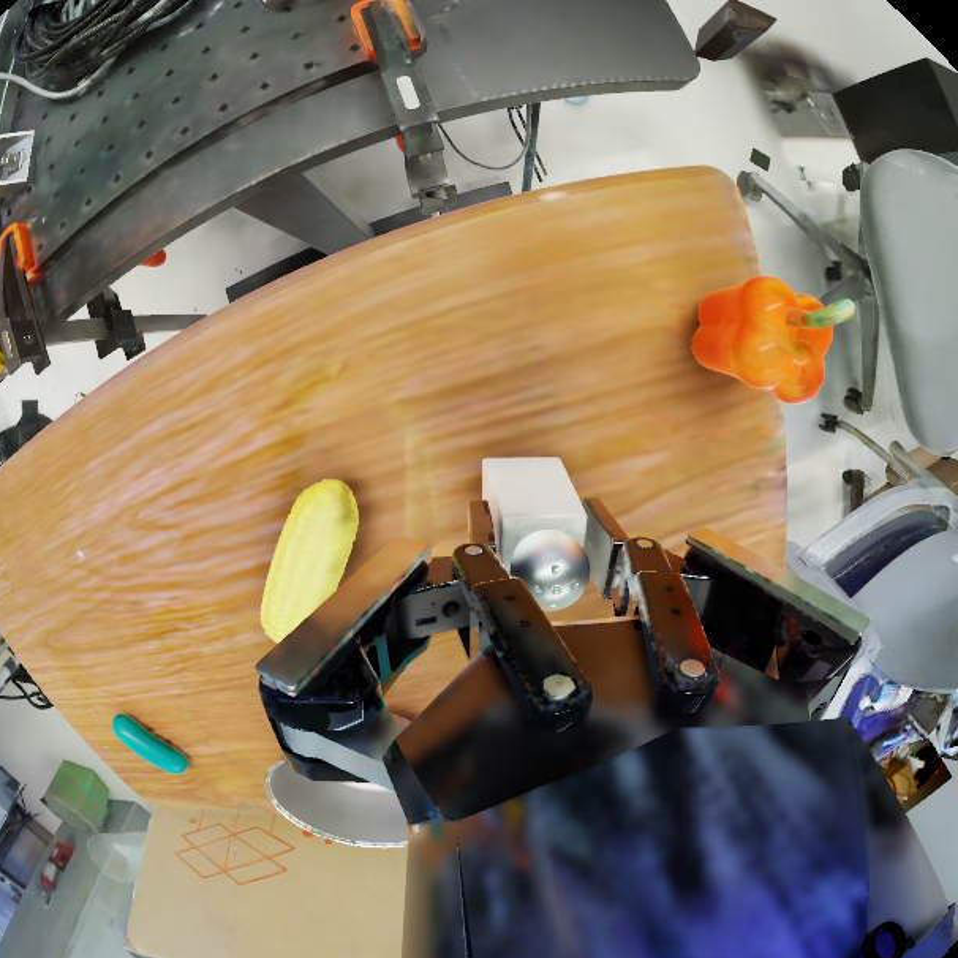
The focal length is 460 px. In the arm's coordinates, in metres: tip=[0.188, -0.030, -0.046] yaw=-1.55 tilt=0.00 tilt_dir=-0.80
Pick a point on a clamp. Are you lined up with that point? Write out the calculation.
Clamp: at (381, 33)
Spot straight below the gripper: (520, 488)
Error right in the image ≈ -0.056 m
Error up in the image ≈ 0.220 m
Image right, in the arm's axes = (cos(yaw), sin(yaw)) = (cos(-1.55), sin(-1.55)) = (0.021, -1.000)
Image up, in the arm's axes = (-sin(yaw), cos(yaw)) = (1.000, 0.021)
Move = error right · image right + error up · image up = -0.056 · (0.021, -1.000) + 0.220 · (1.000, 0.021) = (0.219, 0.061) m
Target = tip + move = (0.188, -0.030) + (0.219, 0.061) = (0.407, 0.031) m
Length of the move = √(0.219² + 0.061²) = 0.227 m
Lined up (within 0.02 m)? 0.227 ≥ 0.02, so no
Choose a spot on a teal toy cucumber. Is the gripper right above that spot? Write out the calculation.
Teal toy cucumber: at (138, 737)
Spot straight below the gripper: (520, 488)
Error right in the image ≈ -0.278 m
Error up in the image ≈ -0.188 m
Image right, in the arm's axes = (cos(yaw), sin(yaw)) = (cos(-1.55), sin(-1.55)) = (0.021, -1.000)
Image up, in the arm's axes = (-sin(yaw), cos(yaw)) = (1.000, 0.021)
Move = error right · image right + error up · image up = -0.278 · (0.021, -1.000) + (-0.188) · (1.000, 0.021) = (-0.194, 0.274) m
Target = tip + move = (0.188, -0.030) + (-0.194, 0.274) = (-0.006, 0.244) m
Length of the move = √((-0.194)² + 0.274²) = 0.336 m
Lined up (within 0.02 m)? 0.336 ≥ 0.02, so no
